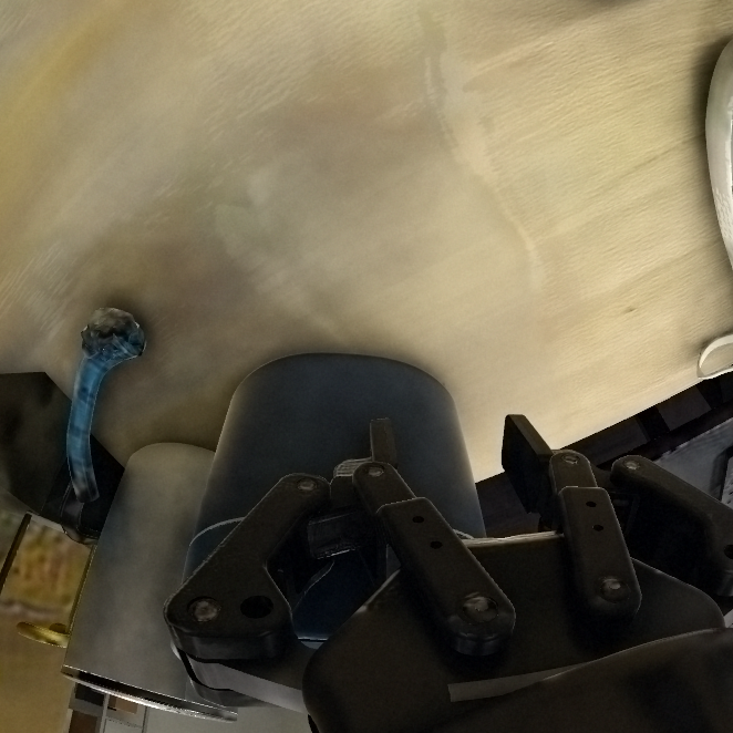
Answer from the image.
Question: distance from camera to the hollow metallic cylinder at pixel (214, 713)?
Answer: From the viewpoint of this photo, the hollow metallic cylinder at pixel (214, 713) is 16.3 cm away.

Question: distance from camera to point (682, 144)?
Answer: From the viewpoint of this photo, point (682, 144) is 15.1 cm away.

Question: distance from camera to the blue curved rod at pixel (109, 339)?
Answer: From the viewpoint of this photo, the blue curved rod at pixel (109, 339) is 18.9 cm away.

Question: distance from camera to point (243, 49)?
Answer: From the viewpoint of this photo, point (243, 49) is 13.3 cm away.

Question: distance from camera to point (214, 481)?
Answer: From the viewpoint of this photo, point (214, 481) is 17.8 cm away.

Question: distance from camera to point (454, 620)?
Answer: From the viewpoint of this photo, point (454, 620) is 6.2 cm away.

